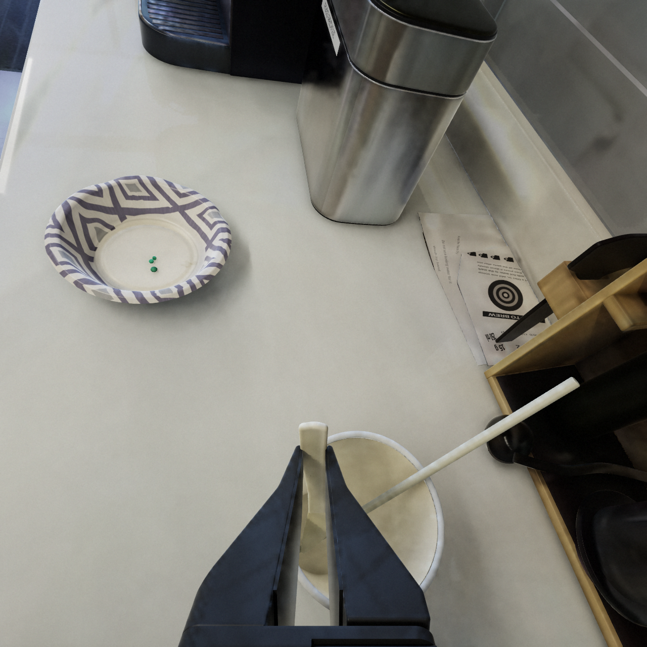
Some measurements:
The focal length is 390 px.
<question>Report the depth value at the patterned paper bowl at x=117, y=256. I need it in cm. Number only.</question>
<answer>37.6</answer>
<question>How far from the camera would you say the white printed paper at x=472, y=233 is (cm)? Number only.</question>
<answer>52.4</answer>
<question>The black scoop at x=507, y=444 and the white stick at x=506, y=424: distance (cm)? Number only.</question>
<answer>20.6</answer>
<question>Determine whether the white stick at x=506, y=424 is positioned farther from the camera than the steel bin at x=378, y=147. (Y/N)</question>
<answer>N</answer>
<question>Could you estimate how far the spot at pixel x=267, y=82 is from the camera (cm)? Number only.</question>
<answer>59.5</answer>
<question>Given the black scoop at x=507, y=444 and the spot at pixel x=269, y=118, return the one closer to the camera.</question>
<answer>black scoop at x=507, y=444</answer>
